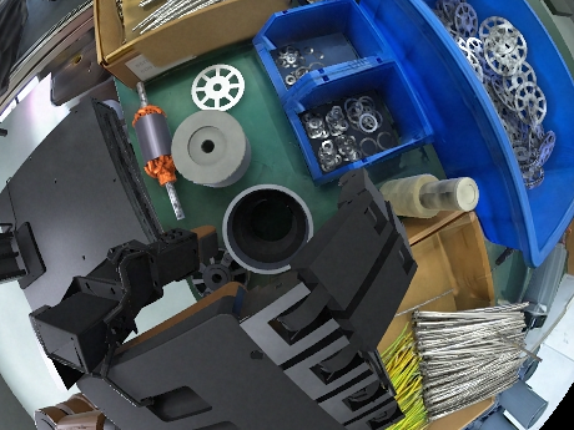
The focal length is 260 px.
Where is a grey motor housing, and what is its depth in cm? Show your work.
Position in the image: (241, 207)
Opposite edges: (239, 265), (291, 190)
Apparent size = √((291 - 239)² + (265 - 190)²) = 91 px
Real size ≈ 7.3 cm
Distance from the camera = focal length · real size / apparent size = 260 · 7.3 / 91 = 20.9 cm
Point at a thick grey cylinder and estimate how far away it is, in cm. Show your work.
Position in the image: (215, 132)
Opposite edges: (170, 148), (250, 148)
Apparent size = 250 - 170 = 80 px
Real size ≈ 9.1 cm
Distance from the camera = focal length · real size / apparent size = 260 · 9.1 / 80 = 29.6 cm
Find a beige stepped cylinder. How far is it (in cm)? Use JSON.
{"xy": [423, 205], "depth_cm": 21.1}
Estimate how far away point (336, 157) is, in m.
0.310
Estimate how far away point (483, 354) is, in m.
0.186
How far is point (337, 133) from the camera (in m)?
0.309
